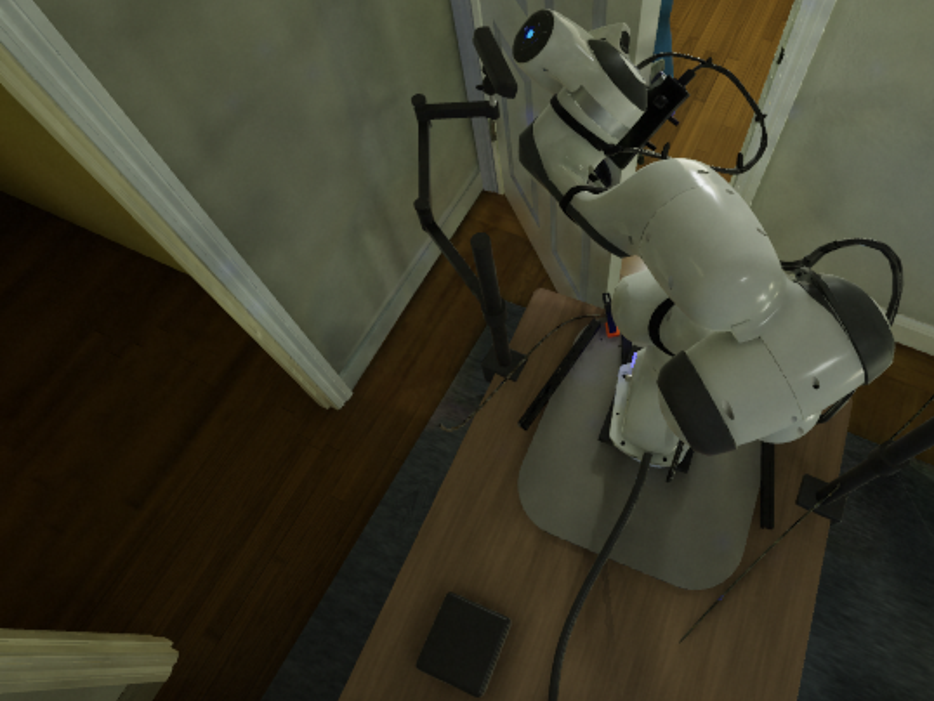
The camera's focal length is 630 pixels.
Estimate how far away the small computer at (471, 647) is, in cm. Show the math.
True span ≈ 11.6 cm
Endpoints: (430, 629), (497, 659)
Span in pixels = sqrt((497 - 430)^2 + (659 - 629)^2) = 73 px
Depth = focal length * true span / span in pixels = 630 * 11.6 / 73 = 100.1 cm
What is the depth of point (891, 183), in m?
1.622
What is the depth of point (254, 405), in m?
2.044
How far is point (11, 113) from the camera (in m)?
1.657
